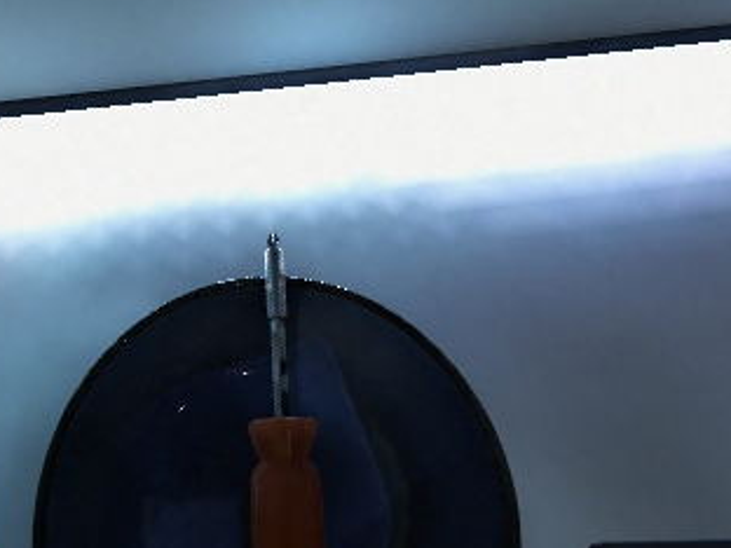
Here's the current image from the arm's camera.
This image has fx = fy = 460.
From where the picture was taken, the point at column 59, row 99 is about 31 cm away.
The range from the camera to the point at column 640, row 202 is 40 cm.
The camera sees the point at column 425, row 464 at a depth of 22 cm.
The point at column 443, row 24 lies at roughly 37 cm from the camera.
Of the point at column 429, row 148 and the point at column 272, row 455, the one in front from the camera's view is the point at column 272, row 455.
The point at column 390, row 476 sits 23 cm from the camera.
